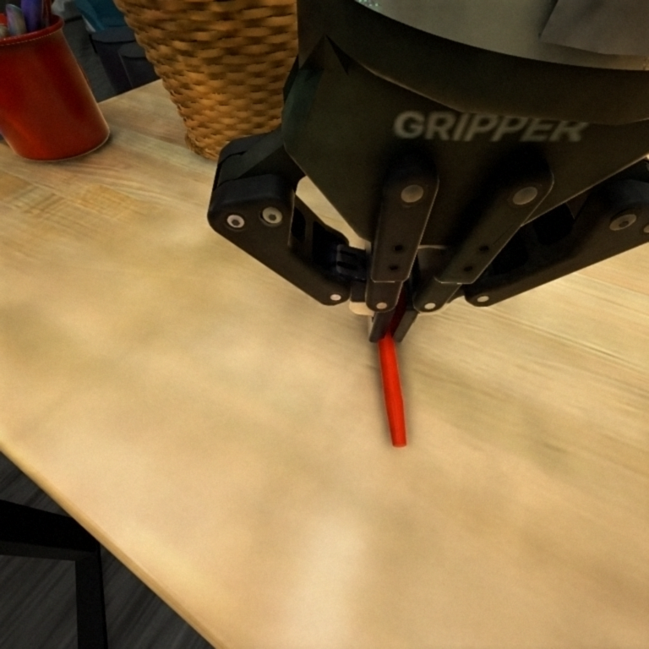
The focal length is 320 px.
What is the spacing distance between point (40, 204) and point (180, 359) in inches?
7.69

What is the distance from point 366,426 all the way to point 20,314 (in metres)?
0.196

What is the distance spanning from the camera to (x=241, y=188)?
82 mm

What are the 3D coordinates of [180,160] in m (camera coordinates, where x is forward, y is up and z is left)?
(0.282, 0.142, 0.126)

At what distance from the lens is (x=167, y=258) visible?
0.206m

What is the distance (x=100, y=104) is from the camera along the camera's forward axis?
0.359 m

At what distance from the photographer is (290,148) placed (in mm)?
71

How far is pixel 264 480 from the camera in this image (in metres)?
0.128

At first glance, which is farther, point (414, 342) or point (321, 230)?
point (414, 342)

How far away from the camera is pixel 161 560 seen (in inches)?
4.43

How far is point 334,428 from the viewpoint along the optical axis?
14.0cm

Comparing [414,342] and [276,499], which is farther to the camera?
[414,342]

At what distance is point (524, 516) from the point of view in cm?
12.0

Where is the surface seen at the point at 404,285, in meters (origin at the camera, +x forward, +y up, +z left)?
(0.138, 0.017, -0.034)

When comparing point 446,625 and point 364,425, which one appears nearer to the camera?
point 446,625

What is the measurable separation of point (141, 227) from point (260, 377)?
0.496 ft

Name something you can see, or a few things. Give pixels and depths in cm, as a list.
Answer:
- grey marker [12, 13]: 21.8 cm
- red cup [42, 84]: 24.3 cm
- red pen [398, 411]: 13.7 cm

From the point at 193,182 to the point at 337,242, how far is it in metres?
0.193
